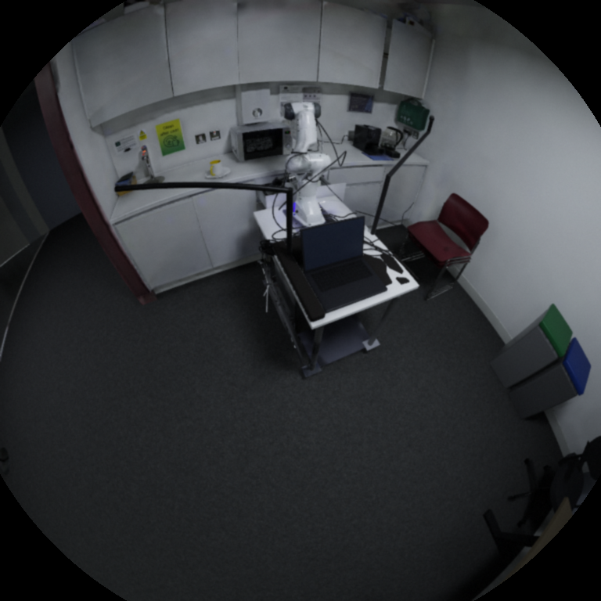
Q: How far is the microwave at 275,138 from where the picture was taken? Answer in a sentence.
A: The microwave at 275,138 appears at a camera distance of 5 feet.
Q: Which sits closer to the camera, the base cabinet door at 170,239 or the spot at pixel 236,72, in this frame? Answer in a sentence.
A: In the depth comparison of the base cabinet door at 170,239 and the spot at pixel 236,72, the closer one is the spot at pixel 236,72.
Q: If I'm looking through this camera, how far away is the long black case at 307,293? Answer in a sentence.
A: The depth of the long black case at 307,293 is 3 feet.
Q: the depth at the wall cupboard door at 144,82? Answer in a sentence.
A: The depth of the wall cupboard door at 144,82 is 3 feet.
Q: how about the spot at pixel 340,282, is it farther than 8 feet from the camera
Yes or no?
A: No
